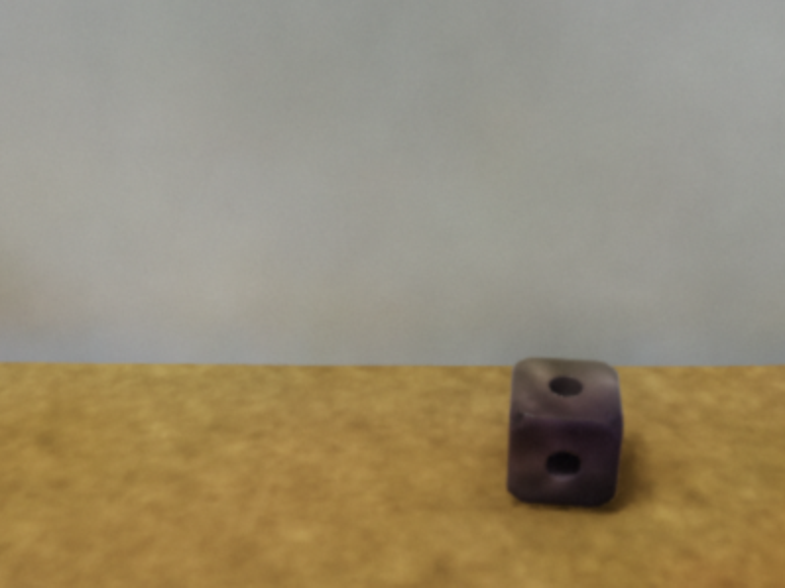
Not the length, the width: how wide is the dark block at x=551, y=410?
Roughly 3.6 cm.
What's the camera's distance to the dark block at x=551, y=410?
Roughly 30.4 cm.
